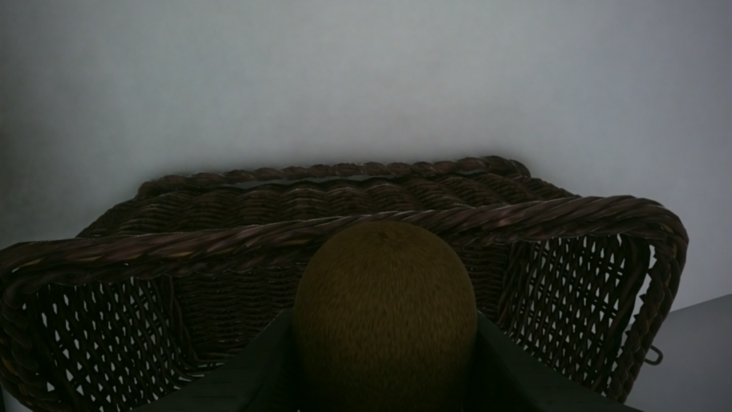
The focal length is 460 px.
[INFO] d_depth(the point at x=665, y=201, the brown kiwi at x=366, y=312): 8.3 inches
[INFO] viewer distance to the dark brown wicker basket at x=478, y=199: 8.7 inches
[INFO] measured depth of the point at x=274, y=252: 7.0 inches
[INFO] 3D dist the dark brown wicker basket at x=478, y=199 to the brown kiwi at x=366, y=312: 5.0 inches
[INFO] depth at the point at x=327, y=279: 4.6 inches
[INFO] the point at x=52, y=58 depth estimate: 8.9 inches
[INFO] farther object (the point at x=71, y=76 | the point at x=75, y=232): the point at x=75, y=232
